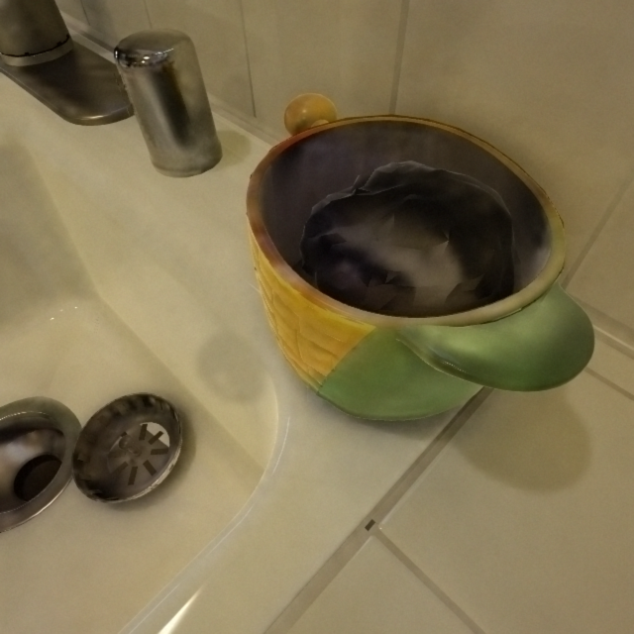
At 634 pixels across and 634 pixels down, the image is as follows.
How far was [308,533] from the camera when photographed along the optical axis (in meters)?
0.156

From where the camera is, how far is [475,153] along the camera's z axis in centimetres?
17.7

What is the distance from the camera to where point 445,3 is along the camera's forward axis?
0.574 ft

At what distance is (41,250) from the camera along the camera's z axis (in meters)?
0.417

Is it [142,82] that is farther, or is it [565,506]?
[142,82]

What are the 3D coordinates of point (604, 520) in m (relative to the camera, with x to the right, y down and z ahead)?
(0.099, 0.070, 0.158)

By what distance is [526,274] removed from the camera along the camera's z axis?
0.534 feet

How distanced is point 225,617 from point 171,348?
0.737 ft

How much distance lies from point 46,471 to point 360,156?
0.422 metres

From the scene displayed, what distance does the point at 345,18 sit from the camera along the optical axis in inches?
8.29

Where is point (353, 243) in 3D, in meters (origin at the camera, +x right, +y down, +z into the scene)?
(0.012, -0.023, 0.146)

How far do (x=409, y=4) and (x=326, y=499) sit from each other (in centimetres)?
19.5

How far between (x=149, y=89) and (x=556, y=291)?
21.4cm

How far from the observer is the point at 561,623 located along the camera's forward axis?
14.1 centimetres

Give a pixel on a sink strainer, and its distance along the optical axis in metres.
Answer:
(116, 439), 0.387 metres

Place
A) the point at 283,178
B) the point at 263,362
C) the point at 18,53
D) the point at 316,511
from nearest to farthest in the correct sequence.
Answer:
the point at 316,511
the point at 283,178
the point at 263,362
the point at 18,53

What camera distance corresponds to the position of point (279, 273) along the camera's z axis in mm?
135

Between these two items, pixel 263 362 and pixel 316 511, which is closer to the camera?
pixel 316 511
